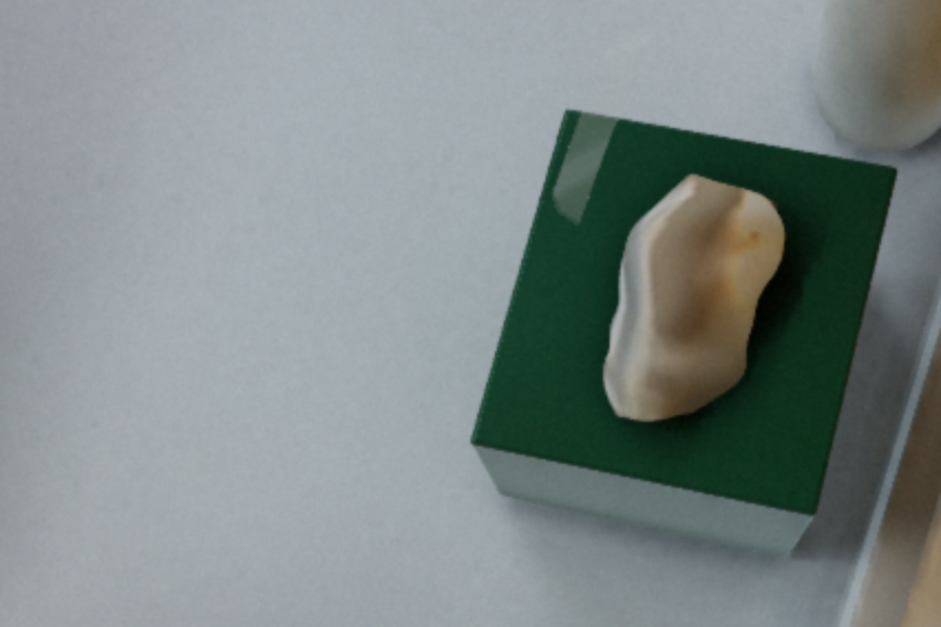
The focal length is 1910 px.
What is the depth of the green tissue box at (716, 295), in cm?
59.4
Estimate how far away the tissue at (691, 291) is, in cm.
56.7
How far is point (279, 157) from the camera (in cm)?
73.2
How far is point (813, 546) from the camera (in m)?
0.684
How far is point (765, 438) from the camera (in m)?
0.575
